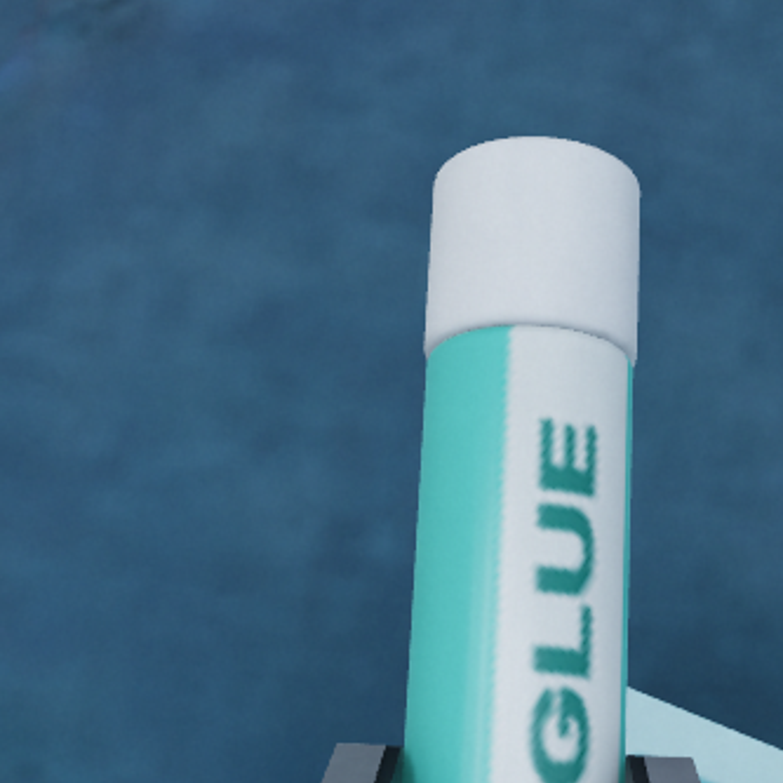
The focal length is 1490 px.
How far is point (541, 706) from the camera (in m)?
0.146
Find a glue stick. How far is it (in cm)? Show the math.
Location: (549, 643)
Edges: (409, 666), (627, 679)
Size in pixels = sqrt((627 - 409)^2 + (679 - 666)^2) = 218 px
True size ≈ 2.3 cm
Distance = focal length * true size / size in pixels = 1490 * 2.3 / 218 = 15.7 cm
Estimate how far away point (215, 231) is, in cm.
35.8
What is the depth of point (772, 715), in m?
0.326
